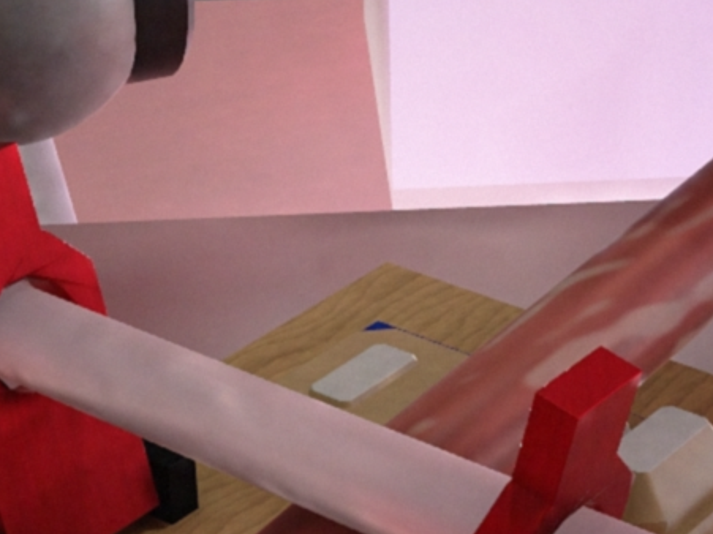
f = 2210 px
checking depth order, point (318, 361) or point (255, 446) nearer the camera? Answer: point (255, 446)
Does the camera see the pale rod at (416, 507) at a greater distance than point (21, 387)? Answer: No.
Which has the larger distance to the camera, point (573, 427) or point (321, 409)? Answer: point (321, 409)
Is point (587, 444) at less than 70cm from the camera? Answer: Yes.
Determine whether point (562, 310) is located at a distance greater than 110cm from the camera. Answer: No.
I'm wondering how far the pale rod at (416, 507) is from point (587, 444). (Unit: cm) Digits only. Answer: 4.5
